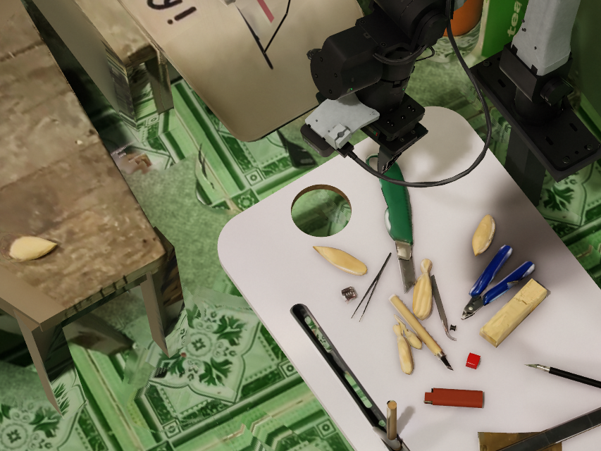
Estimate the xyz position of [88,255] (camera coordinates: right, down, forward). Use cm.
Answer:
(-27.1, 3.8, 208.9)

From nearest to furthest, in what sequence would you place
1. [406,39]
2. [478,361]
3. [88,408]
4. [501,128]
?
[406,39], [478,361], [88,408], [501,128]

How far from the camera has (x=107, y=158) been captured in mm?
2160

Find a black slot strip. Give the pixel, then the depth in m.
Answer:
(345, 371), 2.053 m

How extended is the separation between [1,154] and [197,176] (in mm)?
405

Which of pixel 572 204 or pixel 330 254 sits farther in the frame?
pixel 572 204

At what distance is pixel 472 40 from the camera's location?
255.6cm

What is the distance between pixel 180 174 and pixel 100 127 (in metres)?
0.15

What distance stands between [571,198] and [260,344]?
20.54 inches

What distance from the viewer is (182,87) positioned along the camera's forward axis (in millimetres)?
2570

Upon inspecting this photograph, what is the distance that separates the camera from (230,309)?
2.38 m

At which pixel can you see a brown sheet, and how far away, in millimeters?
(484, 445), 1999 millimeters

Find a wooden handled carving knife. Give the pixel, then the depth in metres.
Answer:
(402, 311), 2.079 metres

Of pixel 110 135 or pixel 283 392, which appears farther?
pixel 110 135

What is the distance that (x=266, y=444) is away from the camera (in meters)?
2.28

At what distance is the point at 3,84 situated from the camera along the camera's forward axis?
2.22m

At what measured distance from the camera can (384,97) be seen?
1.87m

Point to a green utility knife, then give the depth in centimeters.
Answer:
(401, 218), 214.1 centimeters

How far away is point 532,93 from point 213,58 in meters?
0.48

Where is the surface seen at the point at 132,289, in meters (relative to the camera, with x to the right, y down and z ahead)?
(-0.246, 0.094, 2.399)

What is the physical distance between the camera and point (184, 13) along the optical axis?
7.740 ft

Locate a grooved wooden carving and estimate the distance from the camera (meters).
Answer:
(423,285), 2.092 meters

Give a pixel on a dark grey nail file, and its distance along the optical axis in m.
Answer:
[594,417], 2.010 m
